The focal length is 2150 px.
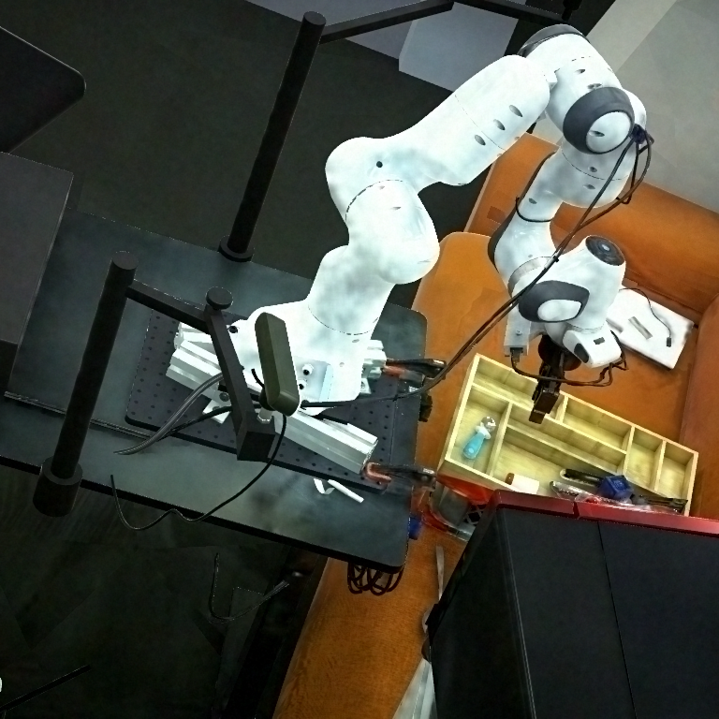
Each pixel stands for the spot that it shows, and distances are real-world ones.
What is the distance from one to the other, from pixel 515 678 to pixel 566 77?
3.306ft

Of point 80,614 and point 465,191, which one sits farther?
point 465,191

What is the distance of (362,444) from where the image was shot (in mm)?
3215

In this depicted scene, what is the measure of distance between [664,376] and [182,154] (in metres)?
1.391

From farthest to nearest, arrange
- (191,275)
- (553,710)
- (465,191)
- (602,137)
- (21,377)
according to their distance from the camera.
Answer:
1. (465,191)
2. (191,275)
3. (21,377)
4. (602,137)
5. (553,710)

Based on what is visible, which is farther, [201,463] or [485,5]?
[485,5]

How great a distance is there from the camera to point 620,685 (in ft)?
7.638

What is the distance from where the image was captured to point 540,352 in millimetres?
3449

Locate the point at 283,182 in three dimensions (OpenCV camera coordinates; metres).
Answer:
(-0.182, -0.423, 5.120)

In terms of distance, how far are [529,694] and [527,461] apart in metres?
1.502

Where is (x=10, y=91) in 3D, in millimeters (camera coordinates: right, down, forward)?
(-690, -531, 4254)

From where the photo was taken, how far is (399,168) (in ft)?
10.008

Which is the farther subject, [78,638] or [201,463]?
[78,638]

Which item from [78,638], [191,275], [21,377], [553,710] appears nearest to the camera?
[553,710]

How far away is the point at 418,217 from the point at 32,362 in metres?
0.644

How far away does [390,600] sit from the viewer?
359.3cm

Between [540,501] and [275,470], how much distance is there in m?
0.785

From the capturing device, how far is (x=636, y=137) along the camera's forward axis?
3.040 metres

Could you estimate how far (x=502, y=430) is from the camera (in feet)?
12.309

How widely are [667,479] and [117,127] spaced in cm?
182.2

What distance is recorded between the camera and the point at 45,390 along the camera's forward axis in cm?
318.1

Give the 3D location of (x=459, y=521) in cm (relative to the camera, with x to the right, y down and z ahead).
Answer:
(17.3, 28.2, 373.3)

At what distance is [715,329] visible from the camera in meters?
4.335
